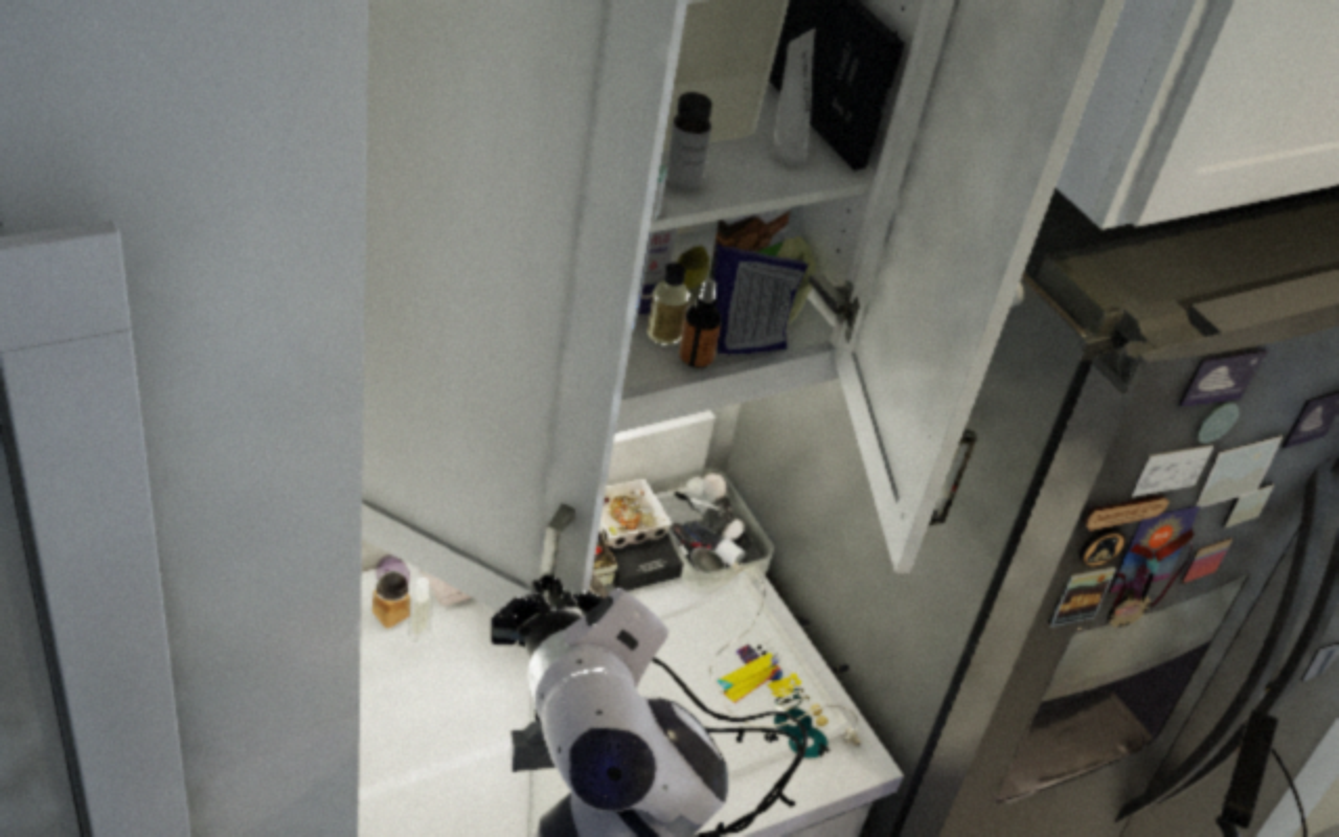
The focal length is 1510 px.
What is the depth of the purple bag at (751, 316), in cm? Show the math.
True size ≈ 13.8 cm
Edge pixels: (745, 353), (762, 253)
Size in pixels = √((762 − 745)² + (353 − 253)²) = 101 px
Distance from the camera = focal length × true size ÷ size in pixels = 1510 × 13.8 ÷ 101 = 206.3 cm
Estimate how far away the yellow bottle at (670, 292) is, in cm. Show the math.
True size ≈ 11.2 cm
Edge pixels: (662, 344), (676, 263)
Size in pixels = √((676 − 662)² + (344 − 263)²) = 82 px
Distance from the camera = focal length × true size ÷ size in pixels = 1510 × 11.2 ÷ 82 = 206.2 cm
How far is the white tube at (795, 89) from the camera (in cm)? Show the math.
True size ≈ 16.3 cm
Edge pixels: (788, 164), (801, 35)
Size in pixels = √((801 − 788)² + (164 − 35)²) = 130 px
Distance from the camera = focal length × true size ÷ size in pixels = 1510 × 16.3 ÷ 130 = 189.3 cm
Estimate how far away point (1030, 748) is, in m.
2.240
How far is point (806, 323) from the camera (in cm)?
206.3
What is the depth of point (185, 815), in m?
1.300
